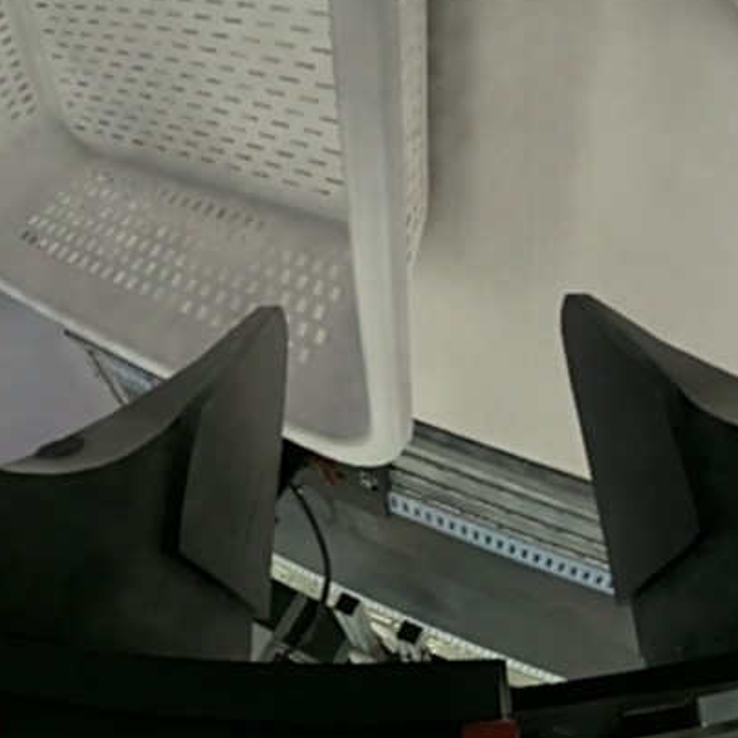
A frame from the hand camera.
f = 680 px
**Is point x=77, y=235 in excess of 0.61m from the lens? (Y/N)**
N

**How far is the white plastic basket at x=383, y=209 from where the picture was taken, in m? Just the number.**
0.172

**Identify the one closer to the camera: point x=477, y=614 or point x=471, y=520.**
point x=471, y=520

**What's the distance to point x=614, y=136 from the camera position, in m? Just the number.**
0.234

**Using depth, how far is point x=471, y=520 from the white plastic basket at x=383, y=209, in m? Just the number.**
0.405

